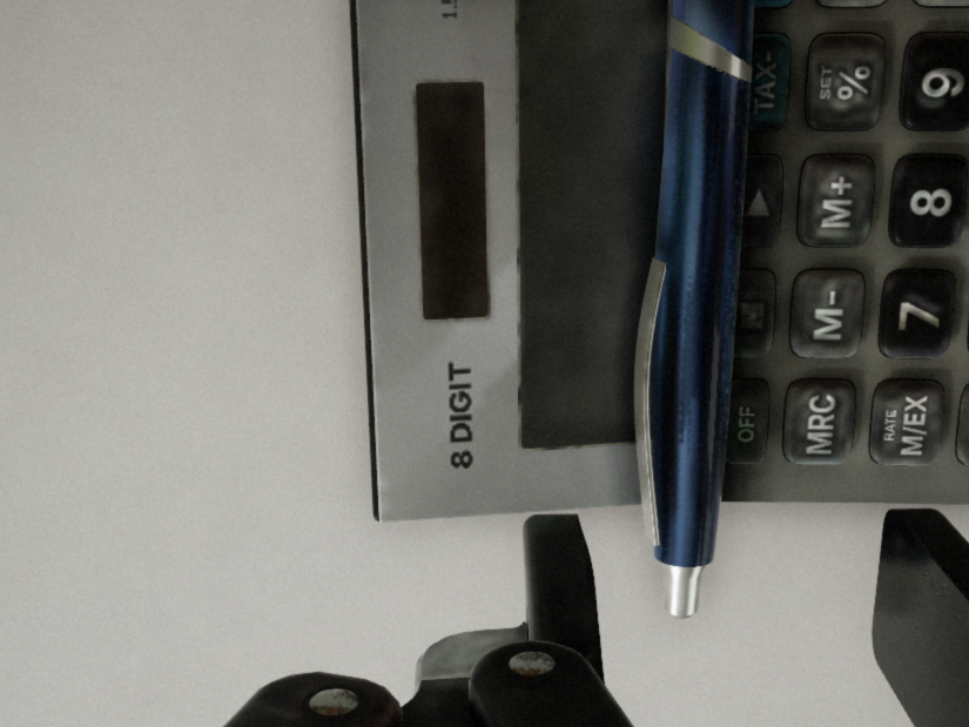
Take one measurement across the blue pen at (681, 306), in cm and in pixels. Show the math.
True size ≈ 1.4 cm
Edges: (642, 304), (736, 310)
Apparent size = √((736 - 642)² + (310 - 304)²) = 94 px
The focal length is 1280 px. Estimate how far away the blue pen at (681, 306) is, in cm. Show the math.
Depth = focal length · true size / apparent size = 1280 · 1.4 / 94 = 19.1 cm
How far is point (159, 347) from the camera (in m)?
0.238
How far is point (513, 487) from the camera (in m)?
0.211
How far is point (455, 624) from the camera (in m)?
0.250
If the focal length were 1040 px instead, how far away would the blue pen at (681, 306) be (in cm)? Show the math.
Depth = focal length · true size / apparent size = 1040 · 1.4 / 94 = 15.5 cm
